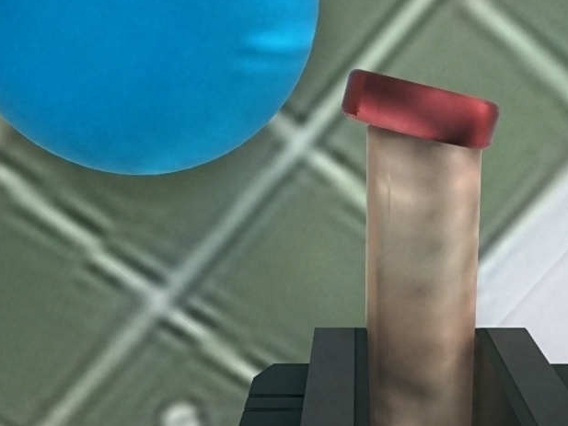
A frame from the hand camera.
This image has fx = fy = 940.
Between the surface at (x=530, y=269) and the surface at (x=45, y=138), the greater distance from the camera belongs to the surface at (x=530, y=269).
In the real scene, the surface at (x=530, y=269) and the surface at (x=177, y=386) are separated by 84 mm, point to point.
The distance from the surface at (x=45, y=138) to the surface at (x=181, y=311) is 65 mm.
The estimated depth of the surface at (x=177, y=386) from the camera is 214 mm.
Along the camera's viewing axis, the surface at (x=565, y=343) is 213 mm out.
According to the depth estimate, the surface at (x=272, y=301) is 210 mm from the camera.
